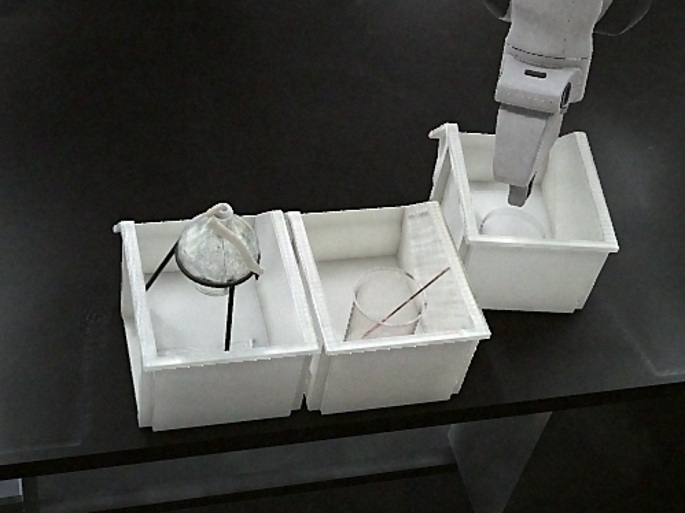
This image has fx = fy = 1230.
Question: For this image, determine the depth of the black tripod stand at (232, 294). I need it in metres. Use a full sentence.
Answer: Looking through the camera, the black tripod stand at (232, 294) is about 1.13 meters away.

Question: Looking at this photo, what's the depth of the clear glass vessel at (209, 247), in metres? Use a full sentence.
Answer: Judging by eye, the clear glass vessel at (209, 247) is 1.11 meters from the camera.

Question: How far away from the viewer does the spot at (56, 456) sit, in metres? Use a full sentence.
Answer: The spot at (56, 456) has a depth from the camera of 1.13 meters.

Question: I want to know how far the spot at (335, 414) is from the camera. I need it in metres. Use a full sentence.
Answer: The spot at (335, 414) sits 1.20 meters from the camera.

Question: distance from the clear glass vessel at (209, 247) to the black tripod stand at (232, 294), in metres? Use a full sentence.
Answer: The black tripod stand at (232, 294) lies at a distance from the clear glass vessel at (209, 247) of about 0.05 meters.

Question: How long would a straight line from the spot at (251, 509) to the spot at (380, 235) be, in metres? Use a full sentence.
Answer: Between the spot at (251, 509) and the spot at (380, 235), the distance is 0.81 meters.

